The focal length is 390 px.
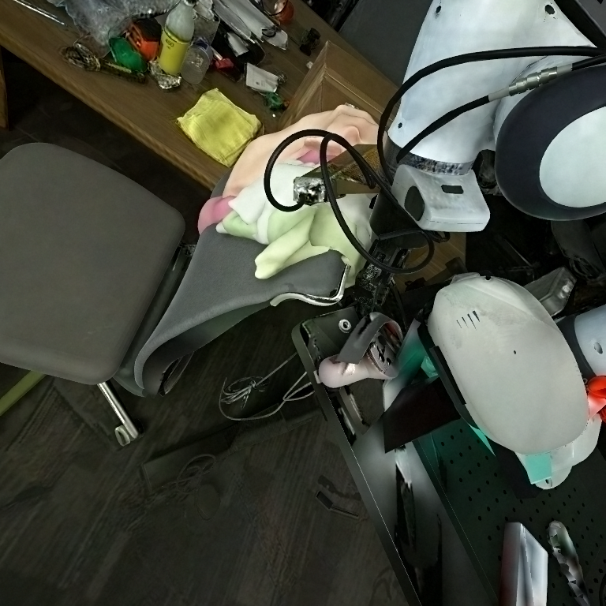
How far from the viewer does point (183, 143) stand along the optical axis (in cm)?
92.5

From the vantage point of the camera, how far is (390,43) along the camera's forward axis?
1.88m

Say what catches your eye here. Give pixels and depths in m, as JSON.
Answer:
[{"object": "white rounded shell", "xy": [493, 331], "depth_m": 0.362}]

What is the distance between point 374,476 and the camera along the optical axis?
0.48 metres

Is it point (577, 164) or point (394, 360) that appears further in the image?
point (394, 360)

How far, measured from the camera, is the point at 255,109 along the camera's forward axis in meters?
1.13

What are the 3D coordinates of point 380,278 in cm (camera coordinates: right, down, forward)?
(8.5, -2.6, 42.8)

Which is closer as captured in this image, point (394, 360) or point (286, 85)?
point (394, 360)

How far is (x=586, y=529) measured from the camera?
631 mm

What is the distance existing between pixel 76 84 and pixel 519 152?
923mm

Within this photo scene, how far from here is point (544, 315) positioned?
357 mm

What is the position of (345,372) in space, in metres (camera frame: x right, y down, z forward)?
(0.047, 0.077, 0.438)

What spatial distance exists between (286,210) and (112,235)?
0.67 metres

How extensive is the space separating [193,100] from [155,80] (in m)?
0.10

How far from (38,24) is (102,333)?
2.280 feet

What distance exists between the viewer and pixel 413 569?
1.501ft

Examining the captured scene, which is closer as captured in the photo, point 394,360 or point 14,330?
point 394,360

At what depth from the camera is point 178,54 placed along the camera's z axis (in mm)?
952
